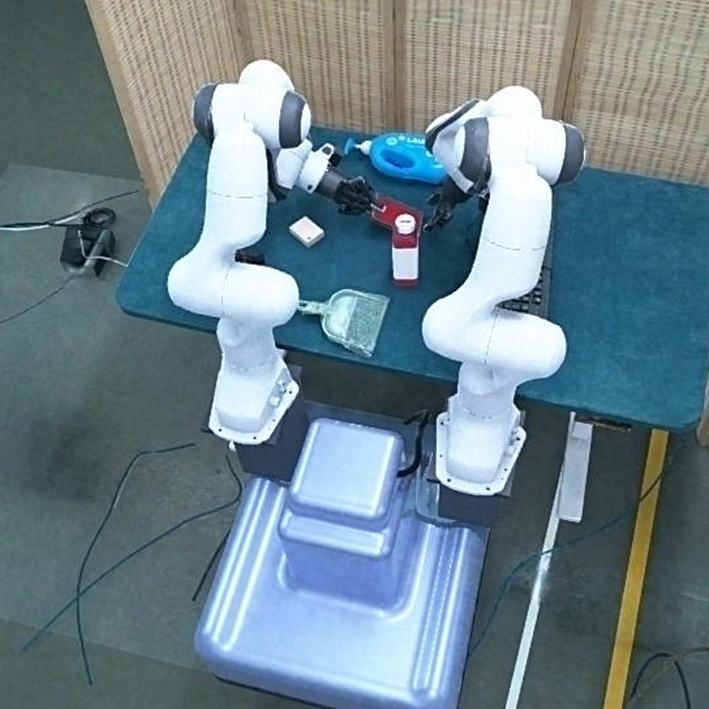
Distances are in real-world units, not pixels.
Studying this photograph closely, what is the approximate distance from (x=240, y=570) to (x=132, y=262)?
80.3cm

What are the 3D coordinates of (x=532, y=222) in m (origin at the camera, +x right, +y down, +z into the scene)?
(0.286, -0.213, 1.425)

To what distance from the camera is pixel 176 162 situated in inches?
106.23

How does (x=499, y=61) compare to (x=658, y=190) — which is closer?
(x=658, y=190)

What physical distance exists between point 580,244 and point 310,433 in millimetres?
819

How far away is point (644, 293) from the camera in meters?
2.04

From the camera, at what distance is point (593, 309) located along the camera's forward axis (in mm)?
2027

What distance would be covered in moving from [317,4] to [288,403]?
1.22 m

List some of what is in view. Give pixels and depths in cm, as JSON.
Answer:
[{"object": "pale green dustpan", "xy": [368, 310], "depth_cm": 204.0}]

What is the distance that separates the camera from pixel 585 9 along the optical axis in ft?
7.18

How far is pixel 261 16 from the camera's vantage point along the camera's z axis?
2.59 m

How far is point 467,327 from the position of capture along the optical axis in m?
1.53

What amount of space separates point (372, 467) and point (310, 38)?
4.600 feet

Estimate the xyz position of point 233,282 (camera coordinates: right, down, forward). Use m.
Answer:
(-0.224, -0.134, 1.629)

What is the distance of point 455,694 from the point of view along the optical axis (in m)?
1.93

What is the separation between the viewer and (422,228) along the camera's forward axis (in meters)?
2.12

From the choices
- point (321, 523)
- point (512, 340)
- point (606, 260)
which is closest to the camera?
point (512, 340)

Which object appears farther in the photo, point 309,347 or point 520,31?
point 520,31
